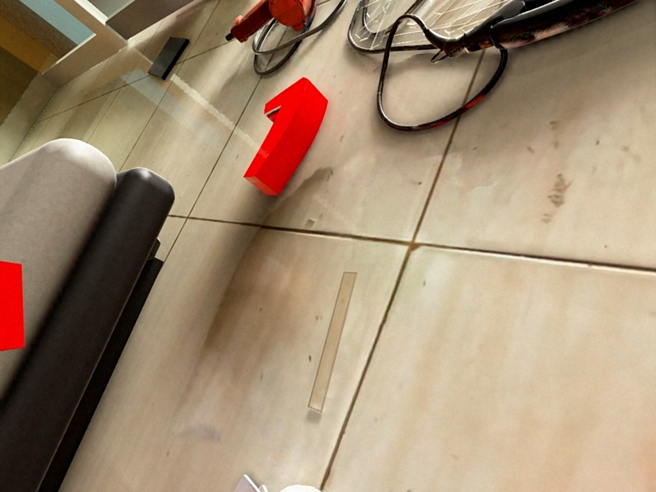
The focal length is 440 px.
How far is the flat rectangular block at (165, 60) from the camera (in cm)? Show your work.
Physical span ≈ 11.9 cm
Edges: (155, 76), (180, 38)
Span in pixels = √((180 − 155)² + (76 − 38)²) = 45 px
Distance = focal length × physical span / span in pixels = 440 × 11.9 / 45 = 116.4 cm
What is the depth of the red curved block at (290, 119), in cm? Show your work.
Physical span ≈ 14.2 cm
Edges: (257, 187), (310, 81)
Span in pixels = √((310 − 257)² + (187 − 81)²) = 119 px
Distance = focal length × physical span / span in pixels = 440 × 14.2 / 119 = 52.5 cm
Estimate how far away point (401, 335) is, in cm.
33.4
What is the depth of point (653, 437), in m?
0.219
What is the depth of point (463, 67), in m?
0.427
